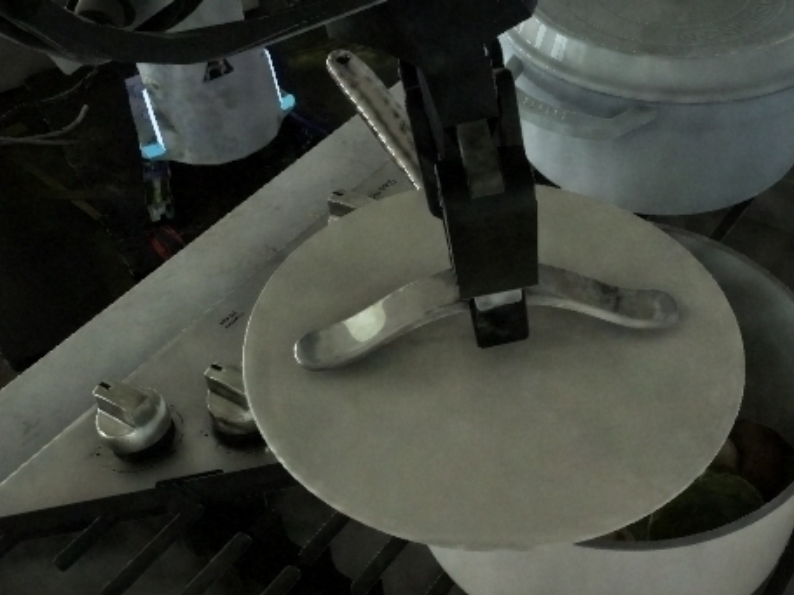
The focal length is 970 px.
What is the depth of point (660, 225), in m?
0.50
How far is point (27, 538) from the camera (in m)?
0.53
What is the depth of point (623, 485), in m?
0.34
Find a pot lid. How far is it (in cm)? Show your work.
Location: (627, 294)
Edge pixels: (242, 368), (745, 368)
Apparent span = 745 - 242 = 503 px
True span ≈ 19.8 cm
Depth = focal length * true span / apparent span = 970 * 19.8 / 503 = 38.2 cm
